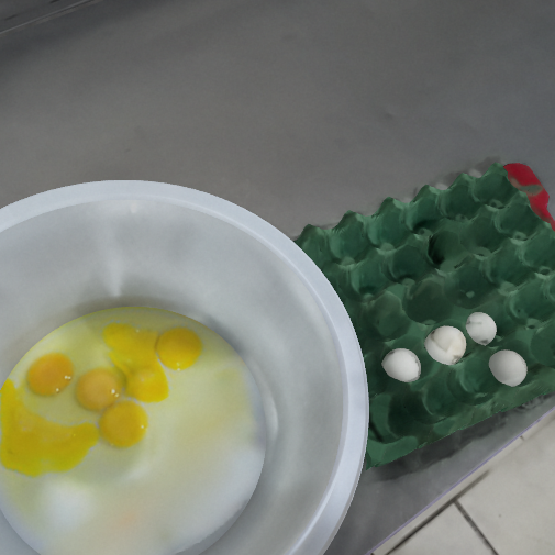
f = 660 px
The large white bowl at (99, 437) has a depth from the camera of 25.2 in.
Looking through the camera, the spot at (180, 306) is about 27.9 in away.
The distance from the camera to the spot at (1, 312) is 24.7 in.
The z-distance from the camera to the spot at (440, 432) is 26.5 in.
